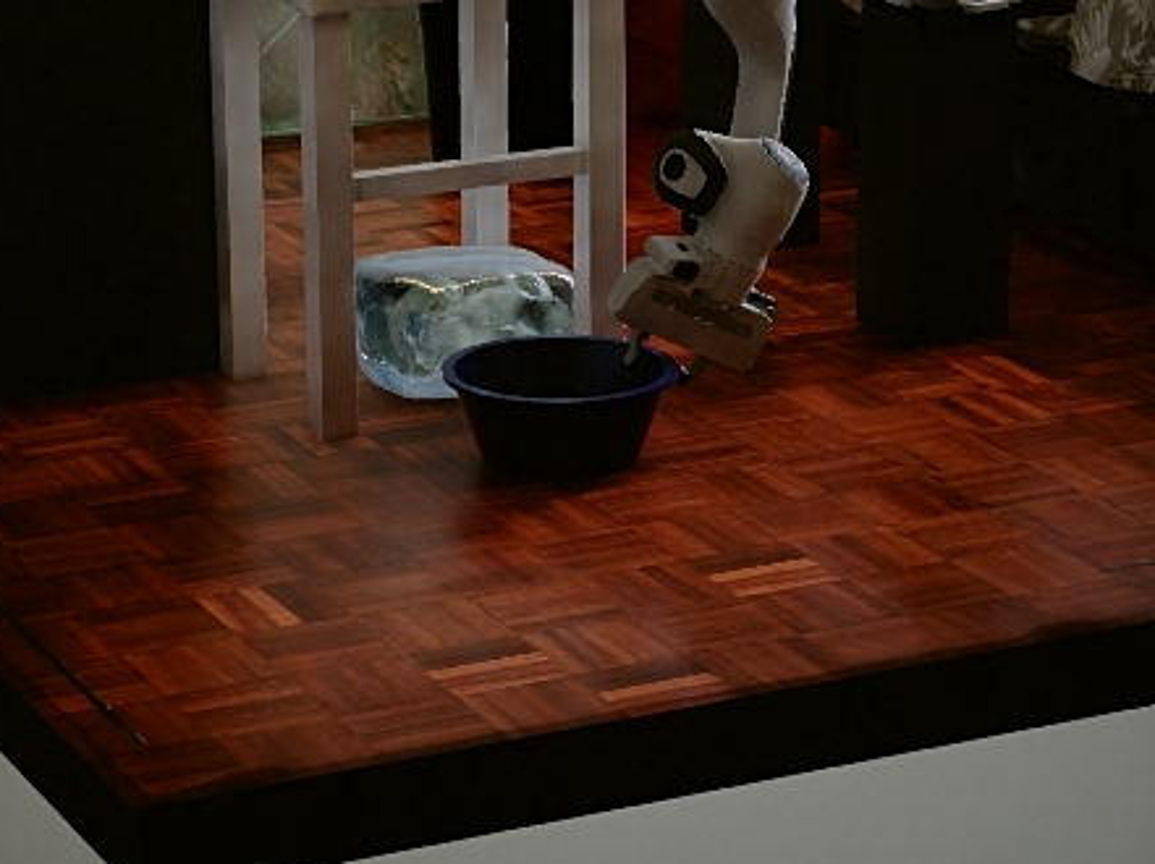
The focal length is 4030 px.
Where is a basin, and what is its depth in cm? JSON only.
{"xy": [564, 435], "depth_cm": 447.6}
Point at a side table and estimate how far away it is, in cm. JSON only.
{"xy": [587, 158], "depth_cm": 470.4}
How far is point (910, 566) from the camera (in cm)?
422.9
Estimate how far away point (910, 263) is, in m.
4.964
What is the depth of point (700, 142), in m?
4.561
